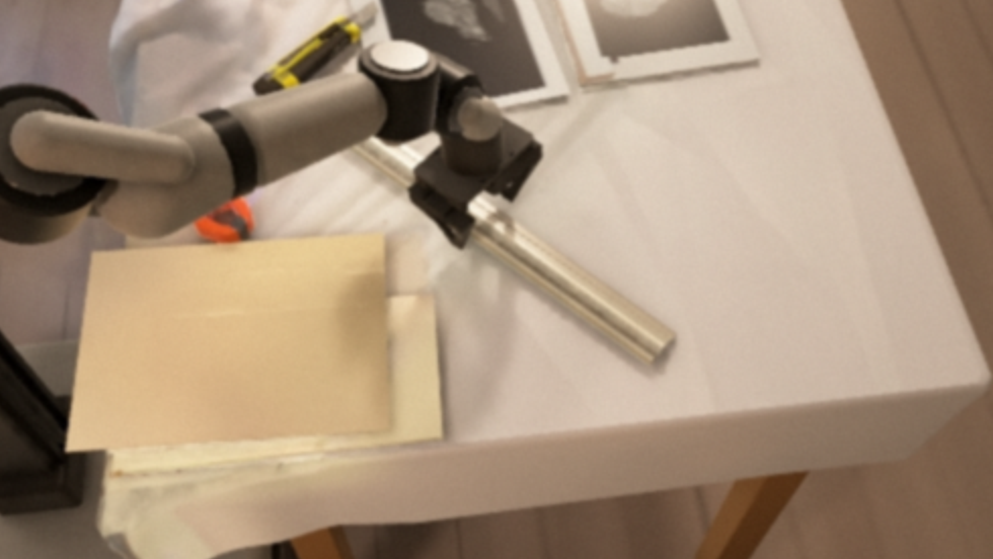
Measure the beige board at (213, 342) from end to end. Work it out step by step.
Actual span ≈ 28.6 cm
Edge pixels: (79, 352), (386, 331)
Apparent span = √((386 - 79)² + (352 - 331)²) = 308 px
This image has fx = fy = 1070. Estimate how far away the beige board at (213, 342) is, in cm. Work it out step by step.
Distance from the camera = focal length × actual span / apparent span = 1070 × 28.6 / 308 = 99.4 cm
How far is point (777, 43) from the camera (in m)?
1.189
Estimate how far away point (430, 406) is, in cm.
96.8
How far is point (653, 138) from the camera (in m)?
1.126
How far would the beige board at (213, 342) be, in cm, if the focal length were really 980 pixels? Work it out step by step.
Distance from the camera = focal length × actual span / apparent span = 980 × 28.6 / 308 = 91.0 cm
